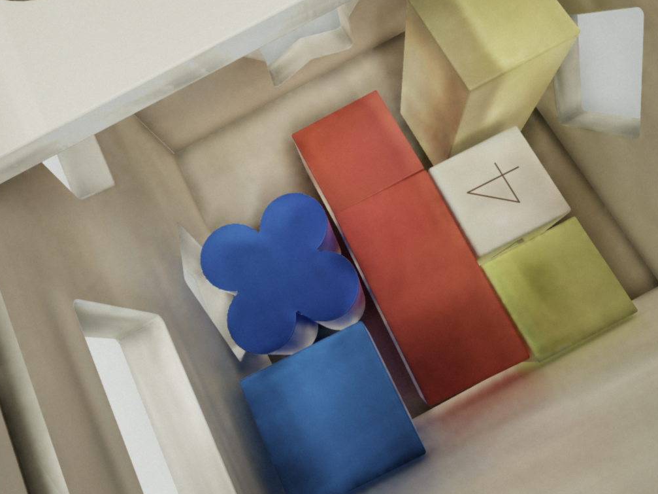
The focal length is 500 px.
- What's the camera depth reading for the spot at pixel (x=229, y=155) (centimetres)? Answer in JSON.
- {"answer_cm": 18.1}
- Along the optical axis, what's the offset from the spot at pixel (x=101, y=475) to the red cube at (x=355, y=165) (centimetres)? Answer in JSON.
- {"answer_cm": 8.9}
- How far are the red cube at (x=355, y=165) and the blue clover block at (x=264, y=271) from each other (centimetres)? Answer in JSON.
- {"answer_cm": 4.2}
